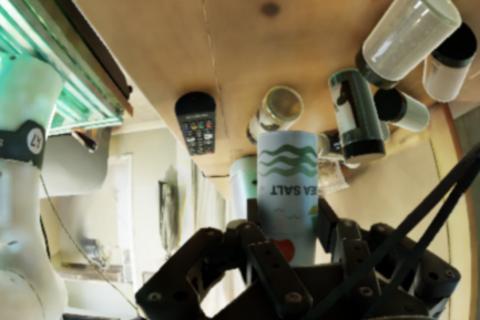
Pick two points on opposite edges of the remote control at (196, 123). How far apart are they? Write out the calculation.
Real span ≈ 4.5 cm
Edges: (178, 123), (216, 123)
Span in pixels = 216 - 178 = 38 px
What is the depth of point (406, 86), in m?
0.239
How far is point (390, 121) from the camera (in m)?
0.241
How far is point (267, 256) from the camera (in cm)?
9.5
